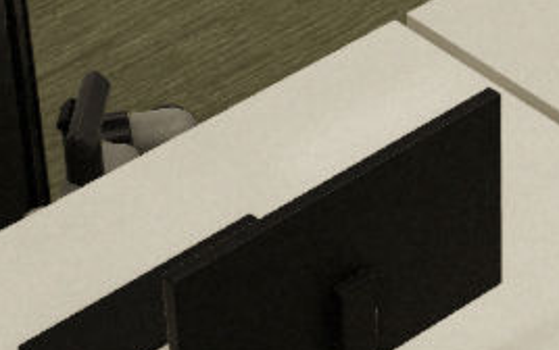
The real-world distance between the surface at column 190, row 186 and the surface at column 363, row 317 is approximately 2.2 feet.
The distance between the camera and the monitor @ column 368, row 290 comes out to 13.1 feet.
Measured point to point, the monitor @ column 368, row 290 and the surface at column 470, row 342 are 1.2 feet apart.
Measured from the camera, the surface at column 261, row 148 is 15.4 feet away.
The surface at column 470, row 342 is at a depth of 14.2 feet.
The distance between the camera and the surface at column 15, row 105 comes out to 15.8 feet.
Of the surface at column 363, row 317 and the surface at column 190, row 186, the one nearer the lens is the surface at column 363, row 317.
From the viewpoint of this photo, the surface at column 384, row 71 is 15.8 feet away.
